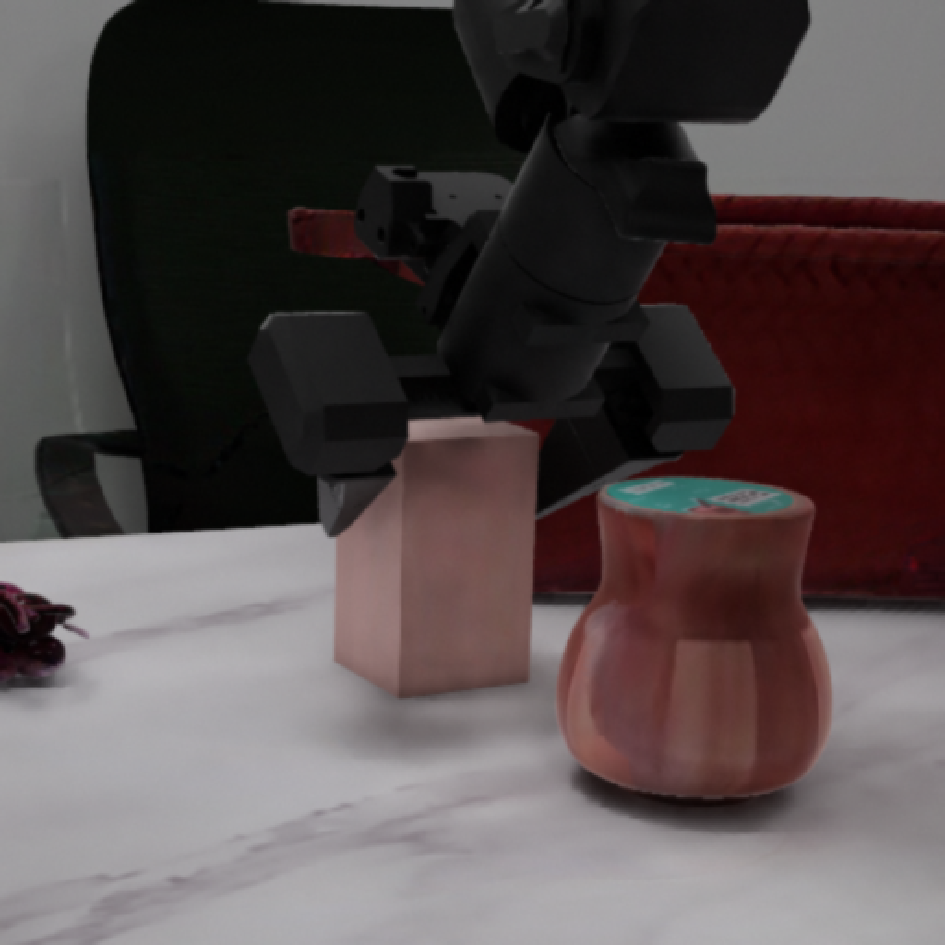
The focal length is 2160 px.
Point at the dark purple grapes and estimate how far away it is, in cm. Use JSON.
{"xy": [23, 613], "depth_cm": 81.2}
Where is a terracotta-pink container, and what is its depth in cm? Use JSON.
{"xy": [705, 628], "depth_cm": 71.2}
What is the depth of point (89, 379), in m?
1.816
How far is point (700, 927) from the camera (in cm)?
63.1
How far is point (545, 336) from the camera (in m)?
0.755
